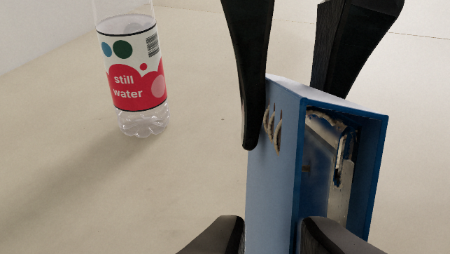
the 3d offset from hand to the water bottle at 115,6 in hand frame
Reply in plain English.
Travel 13.6 centimetres to the left, 8.5 centimetres up and 33.8 centimetres forward.

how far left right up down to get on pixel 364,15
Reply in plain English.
You'd go 3.7 centimetres to the right and 6.0 centimetres up.

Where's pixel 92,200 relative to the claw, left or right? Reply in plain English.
Hmm, left.

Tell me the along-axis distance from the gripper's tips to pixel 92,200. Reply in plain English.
About 30.3 centimetres along the axis.

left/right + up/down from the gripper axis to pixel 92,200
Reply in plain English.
The sideways and vertical offset from the gripper's axis to pixel 92,200 is 16.0 centimetres to the left and 9.8 centimetres down.

